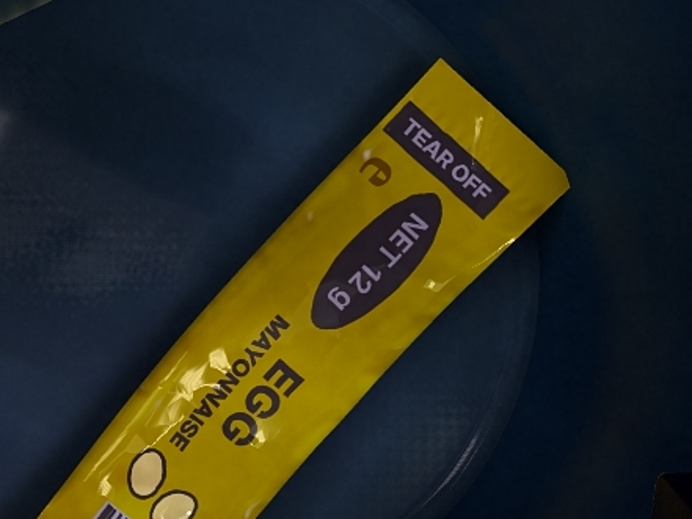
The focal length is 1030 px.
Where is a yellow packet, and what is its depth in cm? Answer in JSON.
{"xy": [313, 344], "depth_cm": 16.0}
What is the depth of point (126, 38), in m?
0.169
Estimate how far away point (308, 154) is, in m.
0.170
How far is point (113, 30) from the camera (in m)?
0.169
